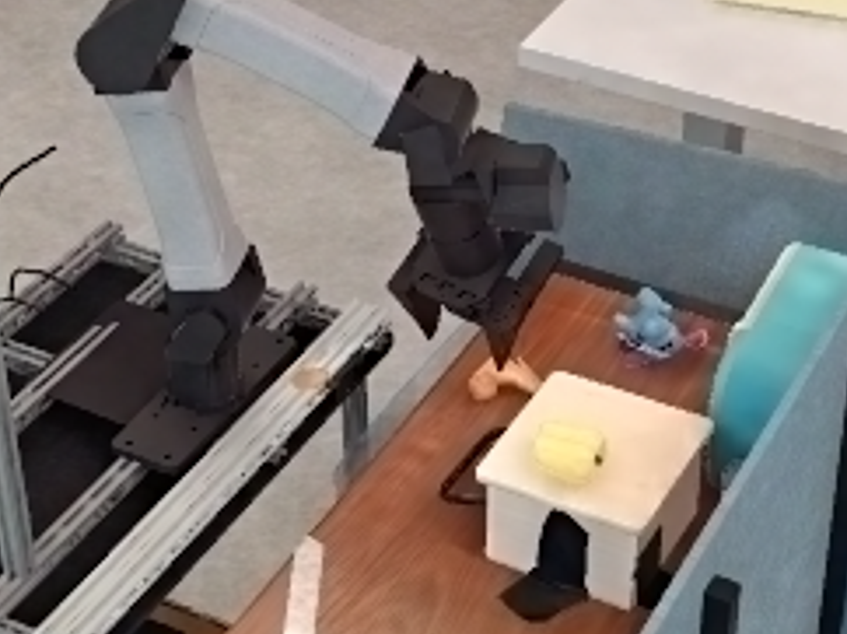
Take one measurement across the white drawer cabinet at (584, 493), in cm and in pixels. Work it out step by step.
True span ≈ 20.5 cm
Opposite edges: (543, 623), (618, 388)
Span in the image = √((618 − 543)² + (623 − 388)²) = 247 px
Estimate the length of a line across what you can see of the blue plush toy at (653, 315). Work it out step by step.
True span ≈ 7.1 cm
Opposite edges: (644, 287), (667, 357)
Span in the image = √((667 − 644)² + (357 − 287)²) = 74 px
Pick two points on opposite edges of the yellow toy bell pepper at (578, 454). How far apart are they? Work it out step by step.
True span ≈ 5.6 cm
Opposite edges: (536, 446), (604, 460)
Span in the image = √((604 − 536)² + (460 − 446)²) = 69 px
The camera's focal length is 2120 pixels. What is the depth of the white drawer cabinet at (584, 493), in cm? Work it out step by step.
Depth = focal length × true span ÷ span in the image = 2120 × 20.5 ÷ 247 = 176.0 cm
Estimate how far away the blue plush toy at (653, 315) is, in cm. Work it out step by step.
Depth = focal length × true span ÷ span in the image = 2120 × 7.1 ÷ 74 = 203.4 cm
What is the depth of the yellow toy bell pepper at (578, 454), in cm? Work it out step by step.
Depth = focal length × true span ÷ span in the image = 2120 × 5.6 ÷ 69 = 172.1 cm
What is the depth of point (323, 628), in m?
1.697
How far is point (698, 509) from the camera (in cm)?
183.1
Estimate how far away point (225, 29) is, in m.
1.658
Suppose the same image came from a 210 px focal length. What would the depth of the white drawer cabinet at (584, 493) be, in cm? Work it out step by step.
Depth = focal length × true span ÷ span in the image = 210 × 20.5 ÷ 247 = 17.4 cm
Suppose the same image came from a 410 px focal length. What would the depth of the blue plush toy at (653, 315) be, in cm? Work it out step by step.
Depth = focal length × true span ÷ span in the image = 410 × 7.1 ÷ 74 = 39.3 cm
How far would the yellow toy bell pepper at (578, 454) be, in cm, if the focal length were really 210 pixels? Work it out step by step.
Depth = focal length × true span ÷ span in the image = 210 × 5.6 ÷ 69 = 17.0 cm
